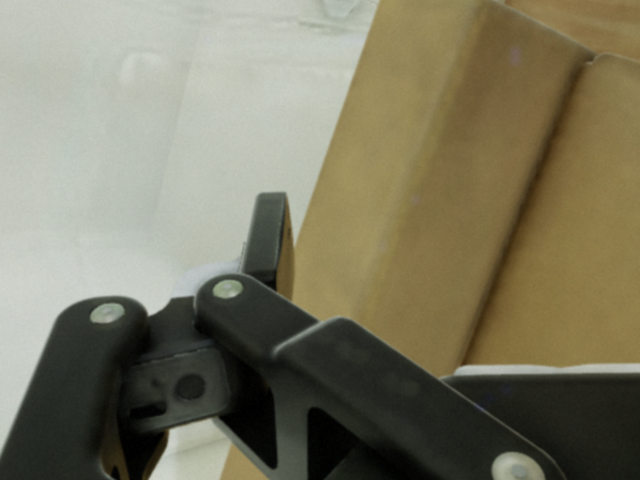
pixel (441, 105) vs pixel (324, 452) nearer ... Pixel (324, 452).
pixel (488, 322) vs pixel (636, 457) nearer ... Pixel (636, 457).
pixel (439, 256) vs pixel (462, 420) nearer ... Pixel (462, 420).
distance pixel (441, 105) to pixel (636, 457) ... 553mm.
